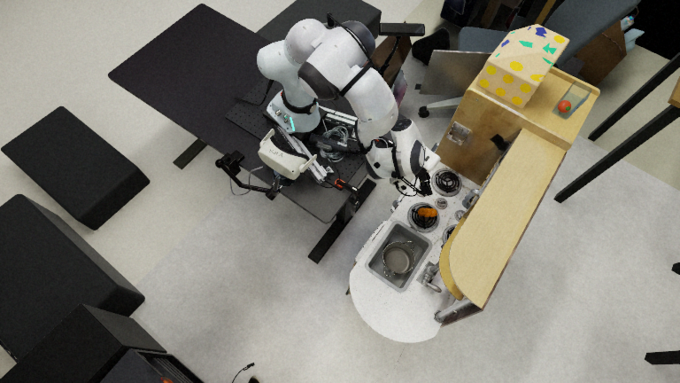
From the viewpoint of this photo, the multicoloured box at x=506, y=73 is 1.20 metres away.
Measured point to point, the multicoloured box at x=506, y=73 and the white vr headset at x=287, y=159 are 0.78 metres apart.
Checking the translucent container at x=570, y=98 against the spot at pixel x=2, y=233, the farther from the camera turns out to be the spot at pixel x=2, y=233.
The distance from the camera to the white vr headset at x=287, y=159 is 1.32 metres.
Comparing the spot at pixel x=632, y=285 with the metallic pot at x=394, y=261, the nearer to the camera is the metallic pot at x=394, y=261.
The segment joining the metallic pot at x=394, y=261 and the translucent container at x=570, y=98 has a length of 0.85 metres.
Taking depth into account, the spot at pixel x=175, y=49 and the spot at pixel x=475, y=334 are 2.02 metres apart.
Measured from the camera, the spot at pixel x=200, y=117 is 1.58 metres away.
